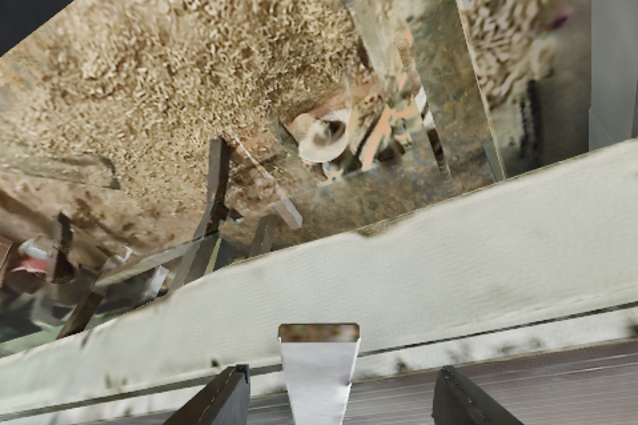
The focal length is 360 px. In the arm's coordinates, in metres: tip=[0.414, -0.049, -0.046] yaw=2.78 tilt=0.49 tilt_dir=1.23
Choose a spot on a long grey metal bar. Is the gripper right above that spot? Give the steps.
Long grey metal bar: pixel (324, 357)
Where the gripper would land: (340, 358)
Error right in the image ≈ -0.004 m
Error up in the image ≈ 0.000 m
Image right, in the arm's axes = (cos(yaw), sin(yaw)) = (cos(2.78), sin(2.78)) = (-0.935, 0.354)
Image up, in the arm's axes = (-sin(yaw), cos(yaw)) = (-0.354, -0.935)
Move = error right · image right + error up · image up = -0.004 · (-0.935, 0.354) + 0.000 · (-0.354, -0.935) = (0.004, -0.001) m
New position = tip + move = (0.414, -0.049) + (0.004, -0.001) = (0.418, -0.050) m
Length of the move = √(0.004² + (-0.001)²) = 0.004 m
Lined up (within 0.02 m)? 0.004 < 0.02, so yes
